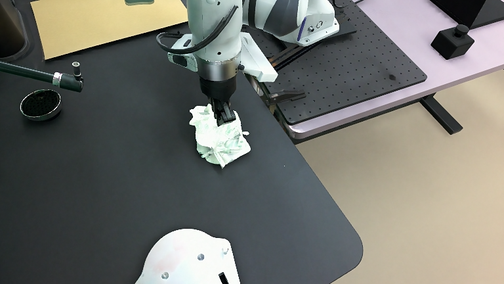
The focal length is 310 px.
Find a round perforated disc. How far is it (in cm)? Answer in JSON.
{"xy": [34, 108], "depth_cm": 74.3}
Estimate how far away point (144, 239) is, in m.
0.619
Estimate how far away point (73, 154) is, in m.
0.718
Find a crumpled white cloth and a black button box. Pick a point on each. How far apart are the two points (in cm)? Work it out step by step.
Crumpled white cloth: pixel (220, 146), depth ≈ 71.4 cm
Black button box: pixel (449, 45), depth ≈ 95.8 cm
Gap in the image plane ≈ 74.8 cm
Depth gap = 95.8 − 71.4 = 24.4 cm
Straight-line distance = √(gap in the image plane² + depth gap²) = √(74.8² + 24.4²) = 78.7 cm
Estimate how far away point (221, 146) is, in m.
0.714
